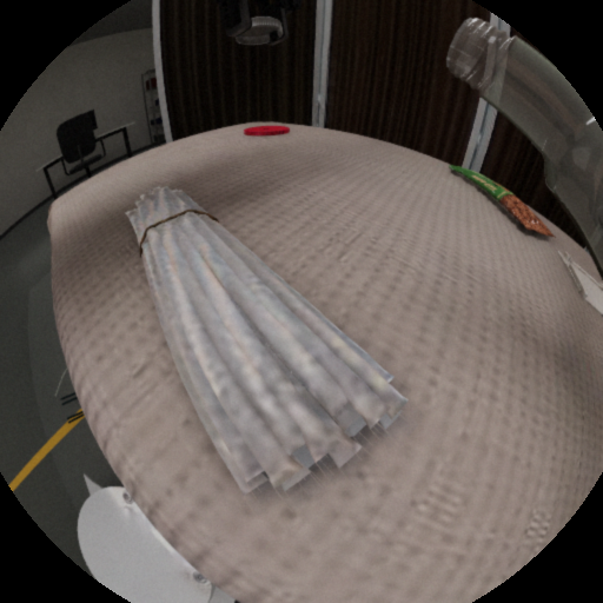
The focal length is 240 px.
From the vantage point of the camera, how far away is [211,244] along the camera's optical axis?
109mm

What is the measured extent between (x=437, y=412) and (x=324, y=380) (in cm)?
5.2

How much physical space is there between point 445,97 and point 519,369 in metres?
0.750

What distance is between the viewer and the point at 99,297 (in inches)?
4.22

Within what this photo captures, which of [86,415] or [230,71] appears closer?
[86,415]

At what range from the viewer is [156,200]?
0.146m

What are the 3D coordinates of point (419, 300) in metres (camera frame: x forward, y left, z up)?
(0.114, -0.062, 0.000)

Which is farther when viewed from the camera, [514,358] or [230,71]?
[230,71]

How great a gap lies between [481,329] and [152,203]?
232mm

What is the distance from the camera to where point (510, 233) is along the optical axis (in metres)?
0.189

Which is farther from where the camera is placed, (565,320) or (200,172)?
(200,172)

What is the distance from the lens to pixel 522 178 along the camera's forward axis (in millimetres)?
400

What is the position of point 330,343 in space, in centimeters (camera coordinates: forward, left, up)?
(8.3, -1.0, -1.5)

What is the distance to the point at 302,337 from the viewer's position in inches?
3.01

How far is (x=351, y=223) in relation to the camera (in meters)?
0.161

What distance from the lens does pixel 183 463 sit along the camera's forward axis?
0.201 feet

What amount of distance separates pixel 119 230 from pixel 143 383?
151 mm
